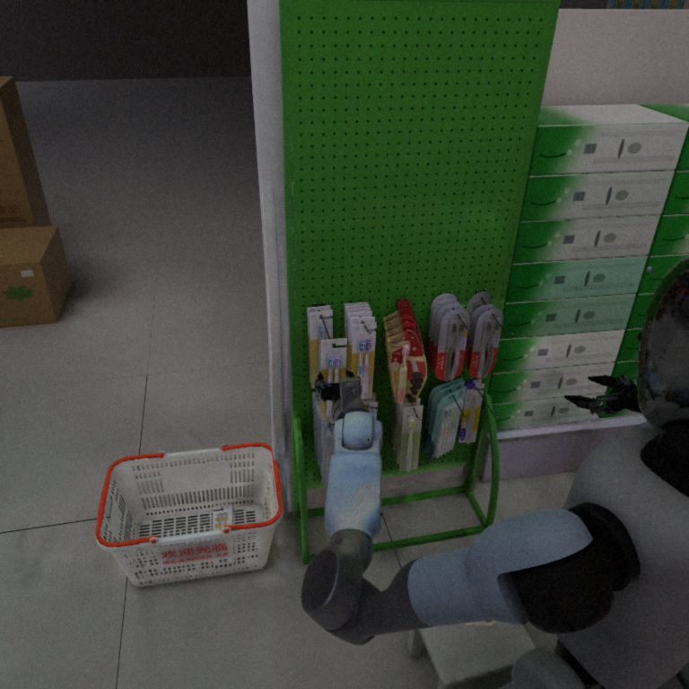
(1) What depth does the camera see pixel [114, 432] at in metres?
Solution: 2.31 meters
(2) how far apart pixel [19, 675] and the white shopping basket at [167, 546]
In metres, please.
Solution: 0.46 meters
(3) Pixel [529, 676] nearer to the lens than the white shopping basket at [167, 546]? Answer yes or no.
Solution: yes
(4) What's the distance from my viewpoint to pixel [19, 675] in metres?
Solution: 1.52 meters
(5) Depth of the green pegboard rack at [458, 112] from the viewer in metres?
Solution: 1.37 meters
